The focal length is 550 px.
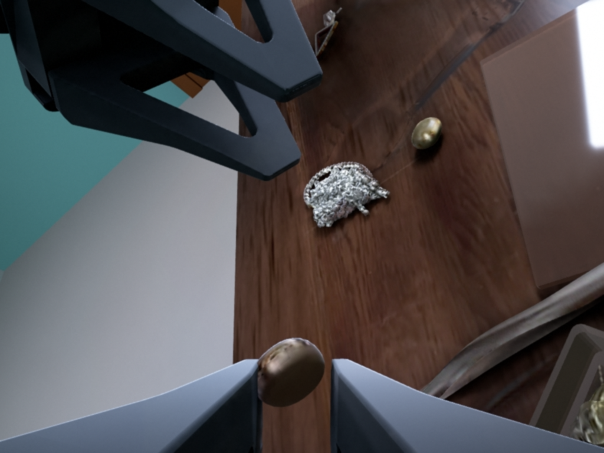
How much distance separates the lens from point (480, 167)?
0.21 m

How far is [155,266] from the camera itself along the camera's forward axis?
200.2cm

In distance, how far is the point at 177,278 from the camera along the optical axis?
1.86 metres

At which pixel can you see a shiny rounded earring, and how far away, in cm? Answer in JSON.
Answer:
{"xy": [286, 358], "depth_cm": 7.8}

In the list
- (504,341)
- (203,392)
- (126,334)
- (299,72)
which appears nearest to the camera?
(203,392)

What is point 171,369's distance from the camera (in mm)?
1624

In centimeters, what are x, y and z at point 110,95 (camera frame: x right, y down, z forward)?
(-5.8, -4.0, 16.6)

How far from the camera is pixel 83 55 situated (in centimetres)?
17.6

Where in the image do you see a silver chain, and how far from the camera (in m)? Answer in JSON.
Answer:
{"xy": [350, 193], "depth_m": 0.242}

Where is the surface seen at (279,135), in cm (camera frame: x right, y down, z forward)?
(-0.7, -2.8, 16.6)

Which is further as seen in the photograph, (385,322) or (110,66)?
(385,322)

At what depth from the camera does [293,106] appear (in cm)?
32.4

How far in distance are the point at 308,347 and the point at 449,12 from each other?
23.4cm

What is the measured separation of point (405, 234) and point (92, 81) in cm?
12.5

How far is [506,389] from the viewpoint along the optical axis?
0.16 meters

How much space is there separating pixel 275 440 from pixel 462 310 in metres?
0.09

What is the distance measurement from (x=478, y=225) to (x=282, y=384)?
0.14 metres

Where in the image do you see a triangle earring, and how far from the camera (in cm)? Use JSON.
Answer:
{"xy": [331, 26], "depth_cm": 32.4}

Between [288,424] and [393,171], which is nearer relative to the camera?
[288,424]

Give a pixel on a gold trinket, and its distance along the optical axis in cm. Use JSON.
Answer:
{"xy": [427, 127], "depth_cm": 22.5}

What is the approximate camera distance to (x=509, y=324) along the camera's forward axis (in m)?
0.16
